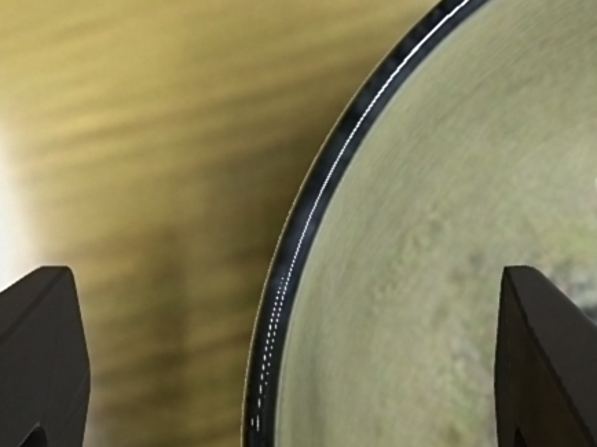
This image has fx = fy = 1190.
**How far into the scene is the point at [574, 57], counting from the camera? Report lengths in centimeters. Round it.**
15 centimeters.

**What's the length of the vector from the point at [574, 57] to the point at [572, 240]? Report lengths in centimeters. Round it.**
3 centimeters.

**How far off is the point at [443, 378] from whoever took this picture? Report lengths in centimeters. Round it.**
16 centimeters.

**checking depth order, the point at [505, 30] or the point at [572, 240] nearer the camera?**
The point at [505, 30].

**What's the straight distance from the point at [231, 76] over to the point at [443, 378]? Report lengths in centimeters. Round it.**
5 centimeters.

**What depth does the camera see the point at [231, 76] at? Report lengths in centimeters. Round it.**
18 centimeters.

